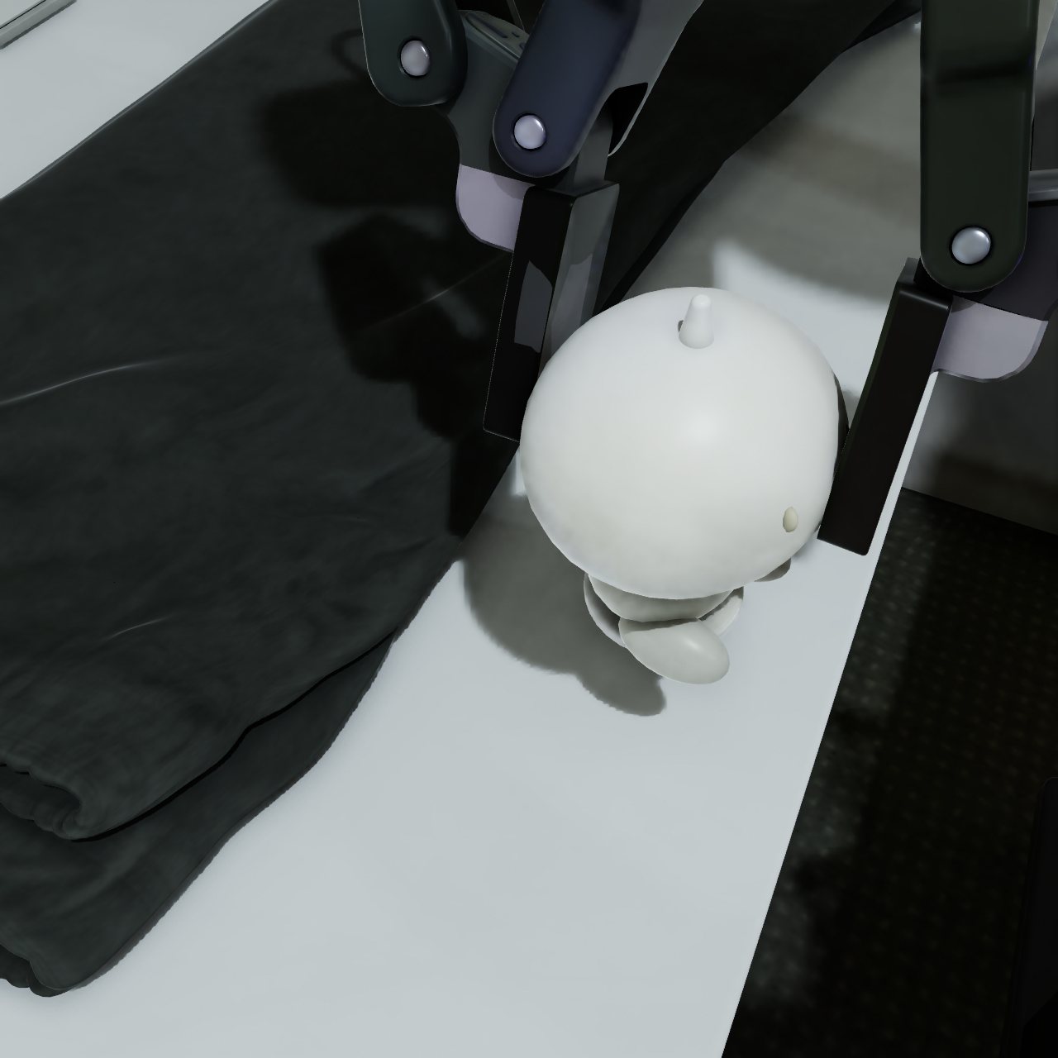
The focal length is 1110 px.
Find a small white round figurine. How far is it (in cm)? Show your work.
Location: (620, 430)
Edges: (538, 378), (802, 546)
Span in the image = √((802 − 538)² + (546 − 378)²) = 313 px
Physical span ≈ 4.4 cm
Depth = focal length × physical span ÷ span in the image = 1110 × 4.4 ÷ 313 = 15.6 cm
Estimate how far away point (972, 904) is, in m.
1.178
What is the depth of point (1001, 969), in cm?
113.0
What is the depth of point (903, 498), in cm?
161.2
